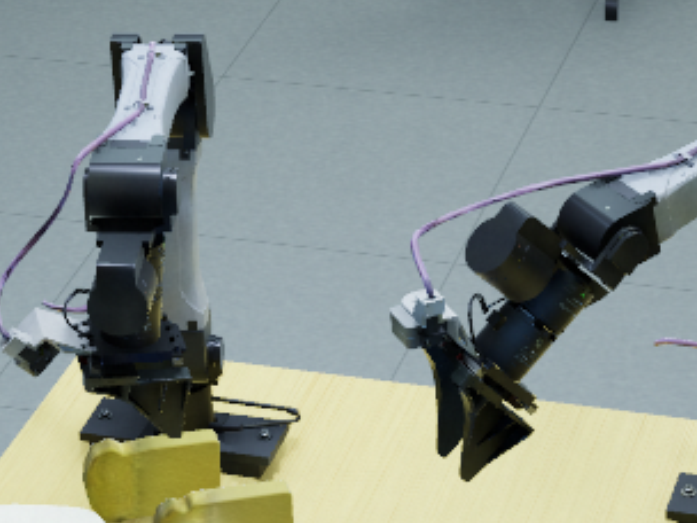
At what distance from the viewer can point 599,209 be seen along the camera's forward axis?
284.7 cm

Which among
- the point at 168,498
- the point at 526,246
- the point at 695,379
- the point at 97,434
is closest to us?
the point at 526,246

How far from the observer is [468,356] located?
2829mm

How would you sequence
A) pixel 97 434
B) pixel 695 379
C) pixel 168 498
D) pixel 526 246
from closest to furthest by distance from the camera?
1. pixel 526 246
2. pixel 168 498
3. pixel 97 434
4. pixel 695 379

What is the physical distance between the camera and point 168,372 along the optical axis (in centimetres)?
295.6

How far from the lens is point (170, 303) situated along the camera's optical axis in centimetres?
318.2

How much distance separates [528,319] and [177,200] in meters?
0.337

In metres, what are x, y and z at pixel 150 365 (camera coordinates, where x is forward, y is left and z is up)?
(3.024, 0.190, -0.100)

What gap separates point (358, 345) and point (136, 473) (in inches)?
72.09

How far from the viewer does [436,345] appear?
287.6cm

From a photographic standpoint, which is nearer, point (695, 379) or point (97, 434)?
point (97, 434)

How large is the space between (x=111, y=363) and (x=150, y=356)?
0.121ft

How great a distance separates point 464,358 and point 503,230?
124 mm

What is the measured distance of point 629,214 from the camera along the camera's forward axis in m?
2.833

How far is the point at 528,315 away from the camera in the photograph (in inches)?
112.01

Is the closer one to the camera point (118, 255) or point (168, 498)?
point (118, 255)

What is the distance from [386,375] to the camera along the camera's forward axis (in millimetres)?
4904

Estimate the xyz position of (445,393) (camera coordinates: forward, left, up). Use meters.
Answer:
(2.901, -0.089, -0.121)

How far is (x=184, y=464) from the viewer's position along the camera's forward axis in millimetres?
3180

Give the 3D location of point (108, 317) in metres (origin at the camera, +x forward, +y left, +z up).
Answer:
(2.850, 0.216, -0.051)

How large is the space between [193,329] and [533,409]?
459 millimetres

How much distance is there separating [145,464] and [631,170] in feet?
2.020
